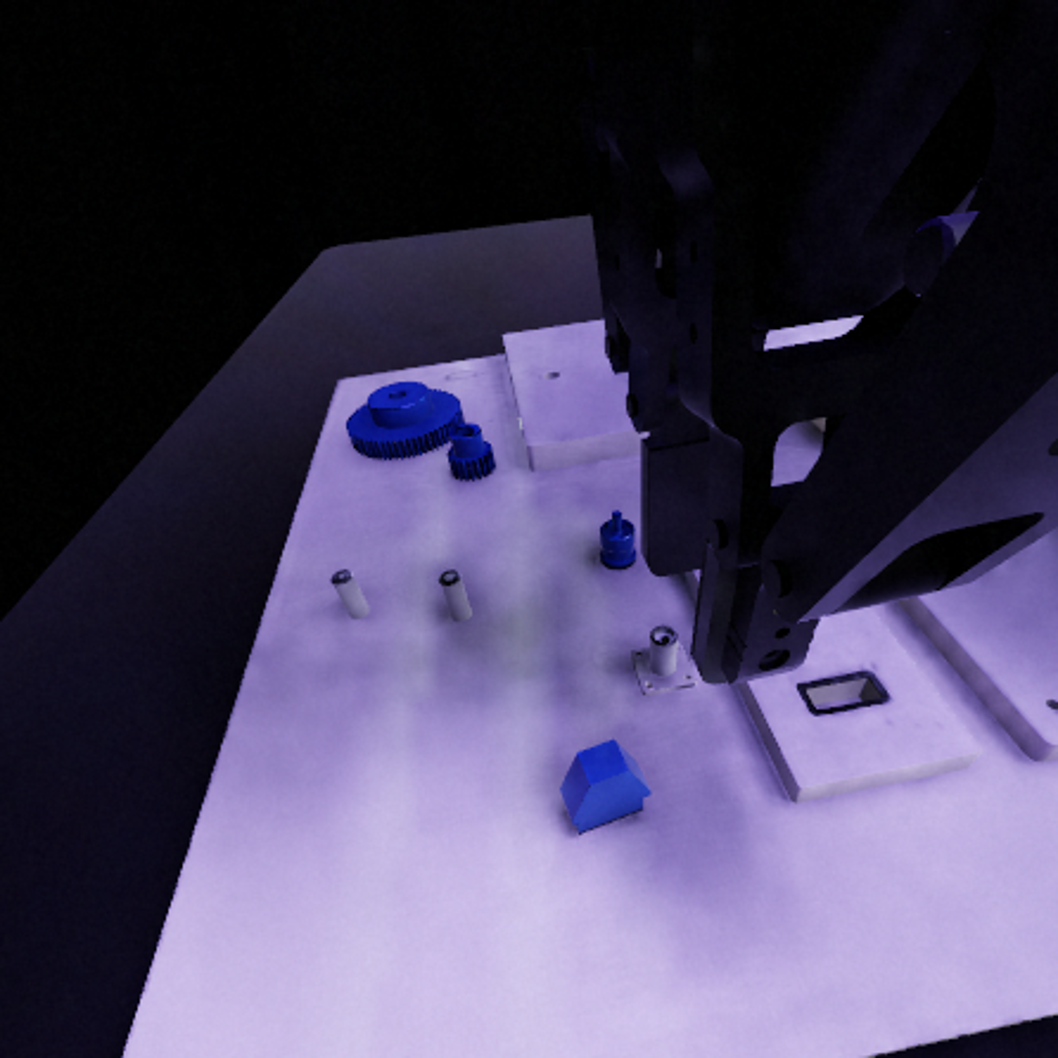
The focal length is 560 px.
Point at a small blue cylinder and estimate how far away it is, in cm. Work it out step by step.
Location: (610, 534)
Edge pixels: (617, 510), (617, 568)
Apparent size = 568 - 510 = 58 px
Real size ≈ 2.3 cm
Depth = focal length · real size / apparent size = 560 · 2.3 / 58 = 22.2 cm
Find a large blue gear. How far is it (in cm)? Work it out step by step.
Location: (380, 423)
Edge pixels: (348, 436), (460, 403)
Apparent size = √((460 - 348)² + (436 - 403)²) = 117 px
Real size ≈ 6.1 cm
Depth = focal length · real size / apparent size = 560 · 6.1 / 117 = 29.2 cm
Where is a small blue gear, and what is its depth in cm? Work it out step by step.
Location: (468, 466)
Edge pixels: (462, 424), (476, 478)
Apparent size = √((476 - 462)² + (478 - 424)²) = 56 px
Real size ≈ 2.6 cm
Depth = focal length · real size / apparent size = 560 · 2.6 / 56 = 26.0 cm
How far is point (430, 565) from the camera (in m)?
0.228
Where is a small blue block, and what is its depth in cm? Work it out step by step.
Location: (596, 774)
Edge pixels: (564, 799), (640, 769)
Apparent size = √((640 - 564)² + (799 - 769)²) = 82 px
Real size ≈ 2.0 cm
Depth = focal length · real size / apparent size = 560 · 2.0 / 82 = 13.7 cm
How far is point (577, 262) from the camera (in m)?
0.544
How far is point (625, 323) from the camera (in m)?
0.101
